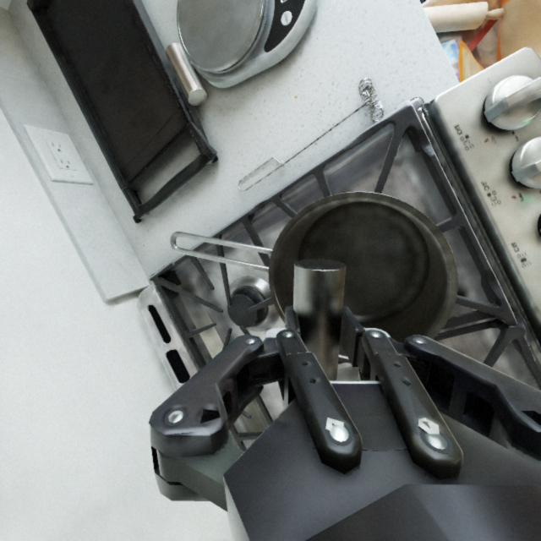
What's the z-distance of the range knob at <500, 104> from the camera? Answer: The range knob at <500, 104> sits about 239 millimeters away.
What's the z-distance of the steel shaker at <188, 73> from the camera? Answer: The steel shaker at <188, 73> sits about 385 millimeters away.
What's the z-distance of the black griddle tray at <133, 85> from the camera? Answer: The black griddle tray at <133, 85> sits about 442 millimeters away.
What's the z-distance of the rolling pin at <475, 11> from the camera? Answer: The rolling pin at <475, 11> sits about 699 millimeters away.
